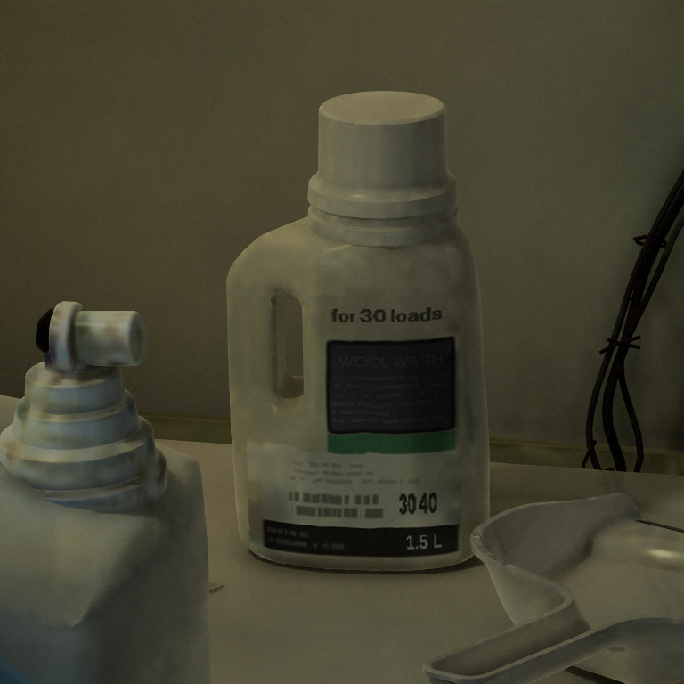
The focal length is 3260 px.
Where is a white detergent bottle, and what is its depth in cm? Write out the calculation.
Location: (365, 500)
Opposite edges: (352, 244), (365, 569)
Apparent size = √((365 − 352)² + (569 − 244)²) = 325 px
True size ≈ 16.2 cm
Depth = focal length × true size ÷ apparent size = 3260 × 16.2 ÷ 325 = 162.5 cm
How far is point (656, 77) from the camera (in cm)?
175.6
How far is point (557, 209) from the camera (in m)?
1.788
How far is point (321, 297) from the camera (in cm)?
153.1
